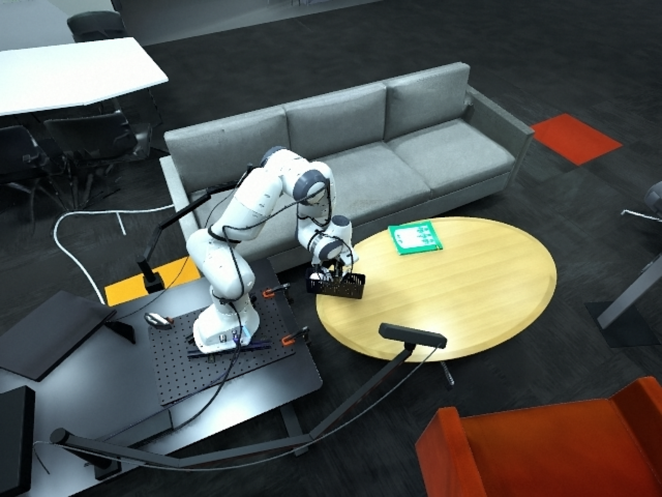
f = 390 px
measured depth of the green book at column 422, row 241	1.95 metres
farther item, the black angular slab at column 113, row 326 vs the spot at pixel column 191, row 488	The spot at pixel column 191, row 488
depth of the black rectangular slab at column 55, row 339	1.34 metres
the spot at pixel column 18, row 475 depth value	1.04 metres
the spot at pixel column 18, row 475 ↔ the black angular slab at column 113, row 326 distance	0.47 metres
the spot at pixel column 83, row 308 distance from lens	1.42 metres
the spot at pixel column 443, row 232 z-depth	2.02 metres
